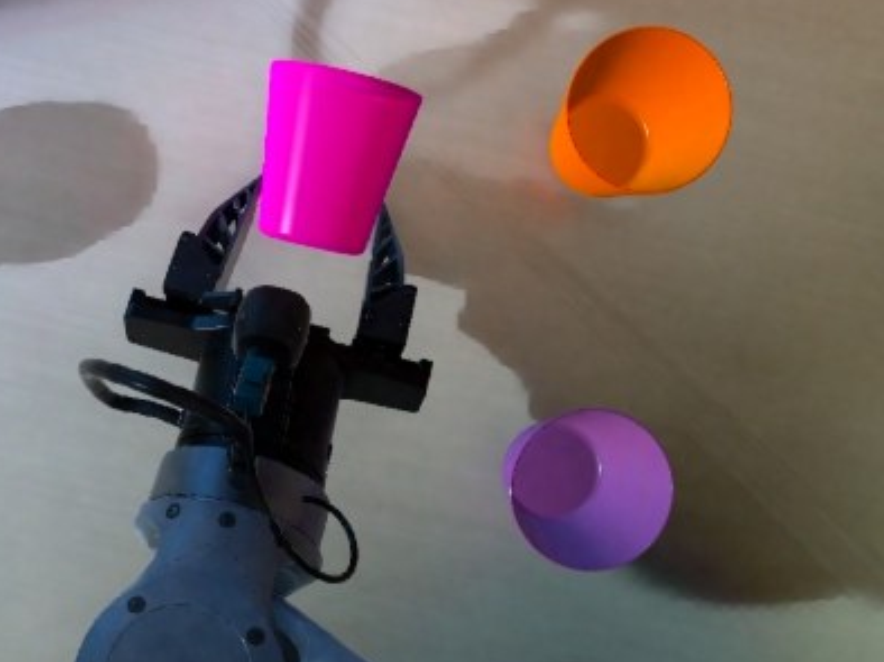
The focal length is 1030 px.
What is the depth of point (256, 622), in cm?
37.7
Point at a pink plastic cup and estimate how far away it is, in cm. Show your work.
Location: (328, 111)
Endpoints: (308, 246), (348, 72)
Apparent span = √((348 - 308)² + (246 - 72)²) = 179 px
True span ≈ 8.1 cm
Distance from the camera = focal length × true span / apparent span = 1030 × 8.1 / 179 = 46.6 cm
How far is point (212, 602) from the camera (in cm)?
37.8
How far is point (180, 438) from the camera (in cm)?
44.2
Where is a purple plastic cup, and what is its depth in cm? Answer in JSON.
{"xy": [613, 481], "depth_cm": 54.3}
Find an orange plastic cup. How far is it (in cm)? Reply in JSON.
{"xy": [658, 140], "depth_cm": 54.3}
